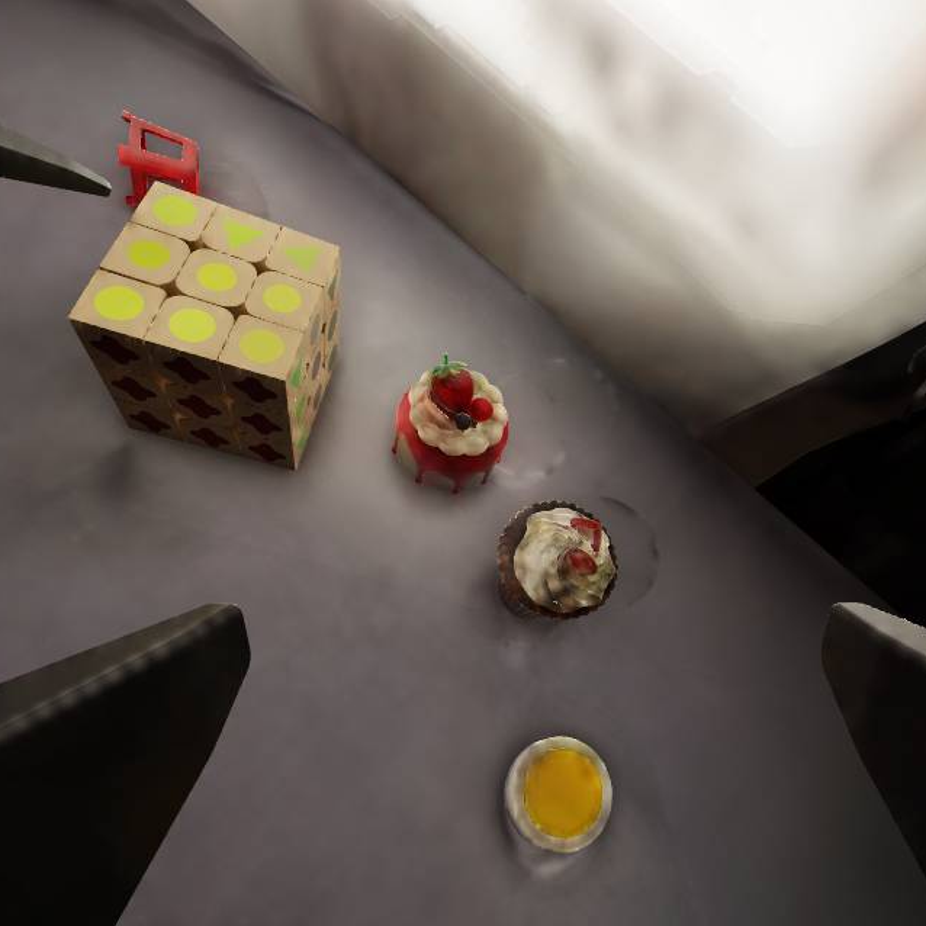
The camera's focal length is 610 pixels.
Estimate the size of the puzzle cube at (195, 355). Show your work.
Physical size: about 12.3 cm
Endpoints: (166, 438), (247, 213)
Size in pixels = sqrt((247 - 166)^2 + (438 - 213)^2) = 239 px
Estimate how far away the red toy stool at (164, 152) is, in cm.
36.3
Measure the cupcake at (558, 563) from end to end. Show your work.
Physical size: about 6.6 cm
Endpoints: (558, 500), (558, 619)
Size in pixels = 619 - 500 = 119 px
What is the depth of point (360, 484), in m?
0.360
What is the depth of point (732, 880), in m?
0.339
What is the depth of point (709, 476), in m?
0.444
